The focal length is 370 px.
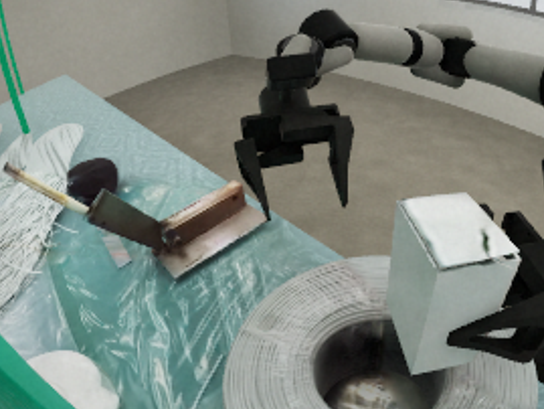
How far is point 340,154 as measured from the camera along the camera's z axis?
0.36m

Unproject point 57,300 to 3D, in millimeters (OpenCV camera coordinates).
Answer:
(-428, 174, 637)

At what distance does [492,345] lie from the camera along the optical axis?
21.9cm

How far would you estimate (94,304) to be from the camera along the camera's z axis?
0.62m

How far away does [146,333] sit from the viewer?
0.55 meters

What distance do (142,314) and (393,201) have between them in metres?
1.67

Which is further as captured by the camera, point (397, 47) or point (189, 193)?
point (189, 193)

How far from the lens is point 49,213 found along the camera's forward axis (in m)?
0.86

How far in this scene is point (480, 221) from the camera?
0.710 ft

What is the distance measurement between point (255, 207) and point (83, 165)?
61.9 cm

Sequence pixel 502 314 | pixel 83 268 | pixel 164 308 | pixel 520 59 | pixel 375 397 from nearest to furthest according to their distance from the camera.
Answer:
pixel 502 314 < pixel 375 397 < pixel 520 59 < pixel 164 308 < pixel 83 268

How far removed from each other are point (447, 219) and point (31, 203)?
0.97 meters

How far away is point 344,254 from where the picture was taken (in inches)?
66.75

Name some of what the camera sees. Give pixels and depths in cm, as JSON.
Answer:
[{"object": "lever cutter", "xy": [199, 235], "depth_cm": 72.7}, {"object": "small white card box", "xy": [447, 241], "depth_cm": 20.5}, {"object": "black pouch", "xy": [87, 183], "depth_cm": 95.2}]

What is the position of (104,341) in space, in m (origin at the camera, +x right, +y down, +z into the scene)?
(-0.284, 0.214, 0.546)

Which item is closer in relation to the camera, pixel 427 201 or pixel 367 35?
pixel 427 201

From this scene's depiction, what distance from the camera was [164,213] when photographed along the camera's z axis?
0.82m

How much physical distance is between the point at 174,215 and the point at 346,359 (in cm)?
43.2
